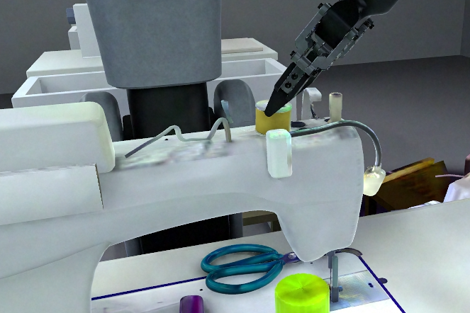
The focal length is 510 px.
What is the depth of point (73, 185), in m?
0.436
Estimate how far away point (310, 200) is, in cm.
53.0
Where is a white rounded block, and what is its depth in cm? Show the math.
Location: (275, 159)
Edges: (282, 128), (282, 177)
Size in the image = 177 − 128 = 49 px
Real size ≈ 4.7 cm
Distance = focal length × real size / size in the image = 510 × 4.7 / 49 = 48.9 cm
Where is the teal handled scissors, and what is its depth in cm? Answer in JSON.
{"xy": [254, 263], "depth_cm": 70.1}
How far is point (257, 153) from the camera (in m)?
0.500
